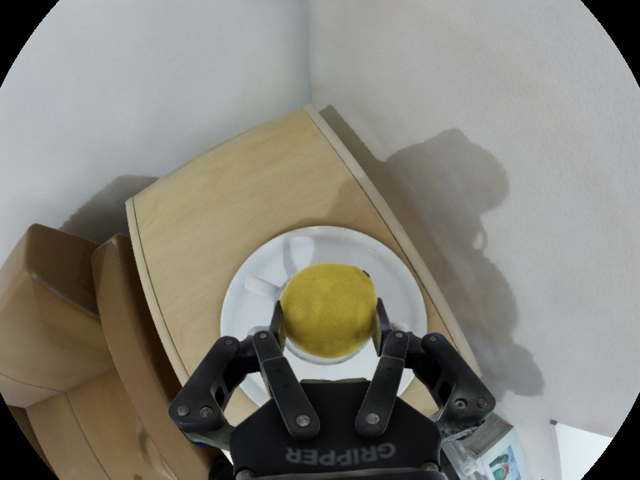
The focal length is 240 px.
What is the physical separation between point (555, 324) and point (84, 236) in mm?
1127

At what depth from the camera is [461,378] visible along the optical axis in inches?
3.38

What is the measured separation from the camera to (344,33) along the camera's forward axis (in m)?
0.322

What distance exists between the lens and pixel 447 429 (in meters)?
0.070

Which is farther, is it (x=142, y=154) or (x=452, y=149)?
(x=142, y=154)

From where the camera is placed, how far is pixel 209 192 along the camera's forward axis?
35.4 cm

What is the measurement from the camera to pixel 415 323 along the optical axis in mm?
295

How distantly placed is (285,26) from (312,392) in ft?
1.960

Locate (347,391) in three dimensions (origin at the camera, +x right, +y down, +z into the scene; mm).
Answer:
(12, 65, 91)

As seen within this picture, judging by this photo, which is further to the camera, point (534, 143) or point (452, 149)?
point (452, 149)

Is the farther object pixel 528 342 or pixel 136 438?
pixel 136 438

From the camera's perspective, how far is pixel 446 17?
0.521ft

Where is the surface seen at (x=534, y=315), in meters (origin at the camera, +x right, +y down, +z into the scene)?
(0.307, 0.108, 0.242)

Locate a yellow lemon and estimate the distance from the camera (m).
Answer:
[311,301], 0.137 m

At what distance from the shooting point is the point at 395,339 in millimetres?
118

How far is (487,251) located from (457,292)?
0.496 ft

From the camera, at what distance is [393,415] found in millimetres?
77

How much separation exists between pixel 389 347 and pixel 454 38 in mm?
300
